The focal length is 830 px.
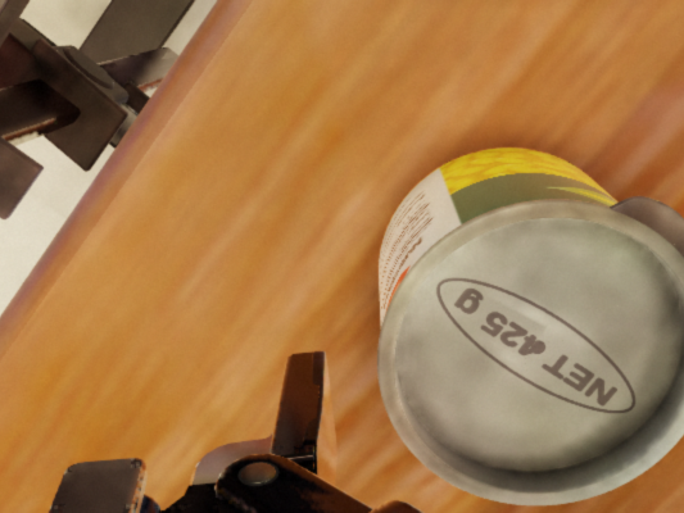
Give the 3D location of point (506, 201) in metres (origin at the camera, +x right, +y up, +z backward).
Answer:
(0.032, 0.011, -0.161)

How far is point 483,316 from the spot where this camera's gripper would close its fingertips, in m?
0.01

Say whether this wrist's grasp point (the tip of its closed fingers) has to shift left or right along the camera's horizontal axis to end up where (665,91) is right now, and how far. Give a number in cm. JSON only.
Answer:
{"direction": "right", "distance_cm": 3.7}

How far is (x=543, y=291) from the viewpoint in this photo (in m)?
0.17

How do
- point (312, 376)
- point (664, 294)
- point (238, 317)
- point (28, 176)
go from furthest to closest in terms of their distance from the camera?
point (238, 317) > point (28, 176) > point (664, 294) > point (312, 376)

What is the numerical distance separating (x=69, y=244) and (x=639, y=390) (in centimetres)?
14.5

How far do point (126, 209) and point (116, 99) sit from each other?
0.08 metres

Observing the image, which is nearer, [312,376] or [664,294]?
[312,376]

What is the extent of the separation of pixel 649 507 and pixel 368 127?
13.6 centimetres

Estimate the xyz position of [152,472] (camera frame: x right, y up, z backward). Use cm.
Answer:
(-5.5, -6.2, -24.0)

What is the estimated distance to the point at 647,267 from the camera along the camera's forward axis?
16.5 centimetres

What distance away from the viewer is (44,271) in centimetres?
22.5

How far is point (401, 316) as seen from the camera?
161mm

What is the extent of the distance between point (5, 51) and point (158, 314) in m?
0.10

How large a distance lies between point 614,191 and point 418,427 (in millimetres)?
83

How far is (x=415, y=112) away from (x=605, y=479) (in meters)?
0.10

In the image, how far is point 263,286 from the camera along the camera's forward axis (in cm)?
22.1

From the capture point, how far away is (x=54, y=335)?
227 mm

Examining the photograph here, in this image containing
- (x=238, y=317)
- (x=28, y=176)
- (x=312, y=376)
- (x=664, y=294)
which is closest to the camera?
(x=312, y=376)

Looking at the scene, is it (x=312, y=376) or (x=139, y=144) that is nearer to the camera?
(x=312, y=376)

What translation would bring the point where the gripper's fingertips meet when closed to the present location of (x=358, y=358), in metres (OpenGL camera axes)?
(-0.037, -0.009, -0.060)

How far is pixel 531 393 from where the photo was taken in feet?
0.57

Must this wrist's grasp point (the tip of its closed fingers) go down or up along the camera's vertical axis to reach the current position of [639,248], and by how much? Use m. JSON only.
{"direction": "up", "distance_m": 0.021}

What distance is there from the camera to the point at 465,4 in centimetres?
19.7

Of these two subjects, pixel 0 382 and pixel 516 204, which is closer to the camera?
pixel 516 204

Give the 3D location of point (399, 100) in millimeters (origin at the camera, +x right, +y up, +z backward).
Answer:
(14, 38, -204)

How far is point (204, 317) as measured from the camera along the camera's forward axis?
22.4 cm
